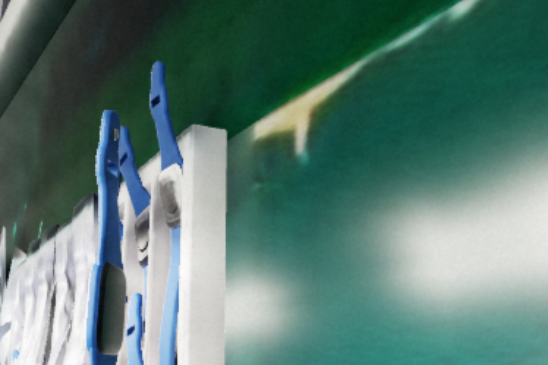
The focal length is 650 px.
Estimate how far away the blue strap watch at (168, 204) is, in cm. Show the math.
Physical size ≈ 22.7 cm
Edge pixels: (163, 63), (174, 356)
Size in pixels = √((174 - 163)² + (356 - 63)²) = 293 px
Depth = focal length · physical size / size in pixels = 650 · 22.7 / 293 = 50.4 cm
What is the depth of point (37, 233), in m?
0.971
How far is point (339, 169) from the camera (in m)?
0.372
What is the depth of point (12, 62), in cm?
138.5
